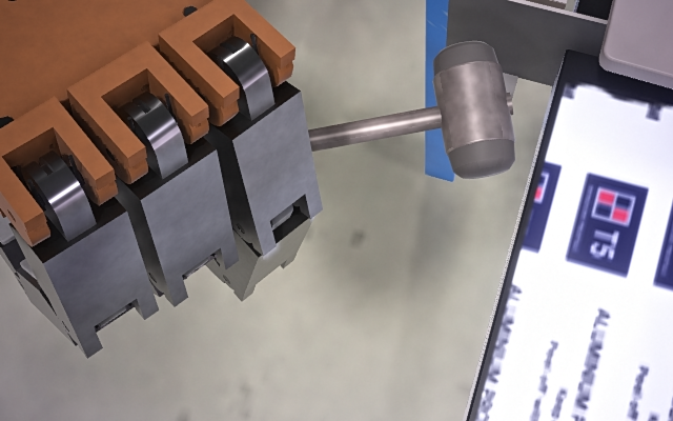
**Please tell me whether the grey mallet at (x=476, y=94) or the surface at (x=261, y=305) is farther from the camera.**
I think the surface at (x=261, y=305).

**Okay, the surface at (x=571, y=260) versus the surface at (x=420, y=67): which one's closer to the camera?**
The surface at (x=571, y=260) is closer to the camera.

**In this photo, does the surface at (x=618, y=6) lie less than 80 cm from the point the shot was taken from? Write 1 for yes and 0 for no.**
1

